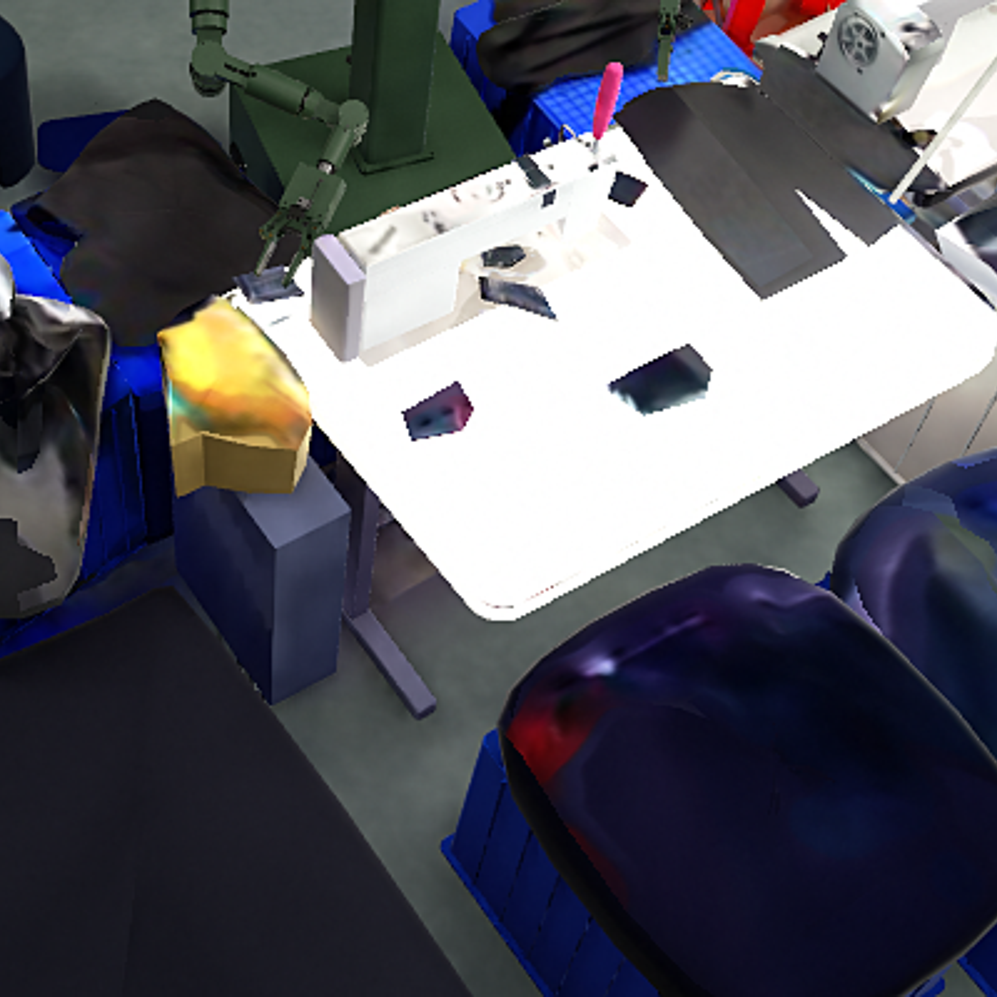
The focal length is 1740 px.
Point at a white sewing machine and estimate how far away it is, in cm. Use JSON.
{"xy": [360, 295], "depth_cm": 299.1}
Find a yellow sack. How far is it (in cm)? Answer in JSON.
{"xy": [240, 407], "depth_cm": 303.5}
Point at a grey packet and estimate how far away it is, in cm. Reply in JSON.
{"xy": [260, 285], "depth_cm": 322.9}
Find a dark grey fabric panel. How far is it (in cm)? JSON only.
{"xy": [704, 160], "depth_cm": 344.2}
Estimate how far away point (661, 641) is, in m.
2.89
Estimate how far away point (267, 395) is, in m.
3.06
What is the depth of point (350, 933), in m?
2.76
